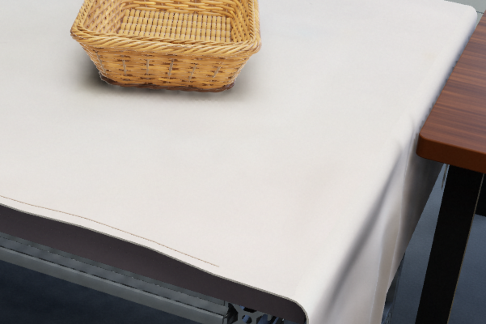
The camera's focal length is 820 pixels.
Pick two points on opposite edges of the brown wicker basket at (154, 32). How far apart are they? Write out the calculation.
Real size ≈ 19.0 cm
Edge pixels: (76, 17), (260, 31)
Apparent size = √((260 - 76)² + (31 - 17)²) = 185 px
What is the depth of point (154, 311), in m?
1.701
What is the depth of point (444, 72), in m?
1.051
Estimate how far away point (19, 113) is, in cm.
79.3
